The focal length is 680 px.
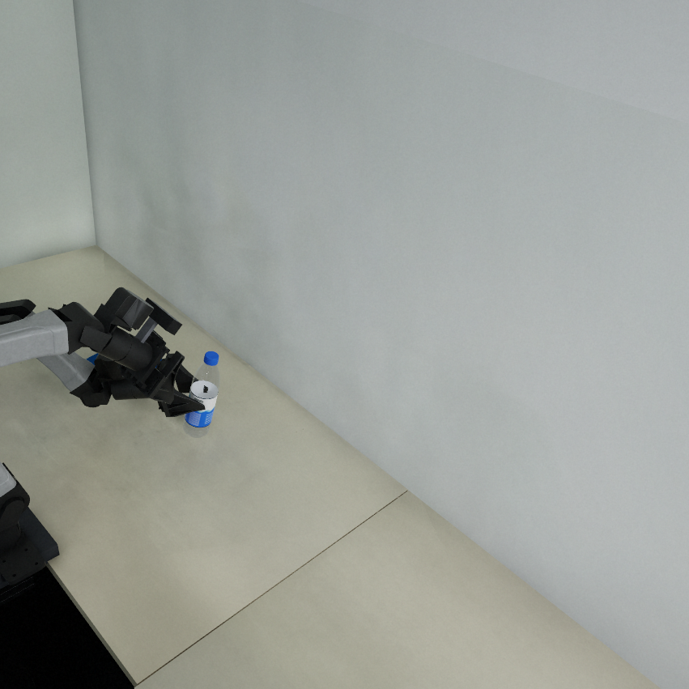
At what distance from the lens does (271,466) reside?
5.056 feet

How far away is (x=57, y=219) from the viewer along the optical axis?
7.066 feet

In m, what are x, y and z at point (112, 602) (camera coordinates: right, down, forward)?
(-0.419, 0.466, 1.207)

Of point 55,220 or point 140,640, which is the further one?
point 55,220

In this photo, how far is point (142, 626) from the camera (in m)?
1.176

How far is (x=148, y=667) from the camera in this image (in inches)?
43.95

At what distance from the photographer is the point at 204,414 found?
1.537 meters

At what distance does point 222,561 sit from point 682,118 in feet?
3.503

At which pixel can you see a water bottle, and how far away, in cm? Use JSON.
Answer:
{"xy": [199, 426], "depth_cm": 155.5}

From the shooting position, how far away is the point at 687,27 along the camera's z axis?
86.2 cm

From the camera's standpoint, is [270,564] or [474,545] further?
[474,545]

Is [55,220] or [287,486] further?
[55,220]

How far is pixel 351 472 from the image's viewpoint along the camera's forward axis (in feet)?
5.115

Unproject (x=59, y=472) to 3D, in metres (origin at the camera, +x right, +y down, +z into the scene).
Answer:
(-0.611, 0.275, 1.445)

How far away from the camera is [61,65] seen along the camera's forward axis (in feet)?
6.390

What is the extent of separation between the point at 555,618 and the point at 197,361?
107.8cm

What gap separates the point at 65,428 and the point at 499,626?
103.5cm

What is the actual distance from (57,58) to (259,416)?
1.169 m
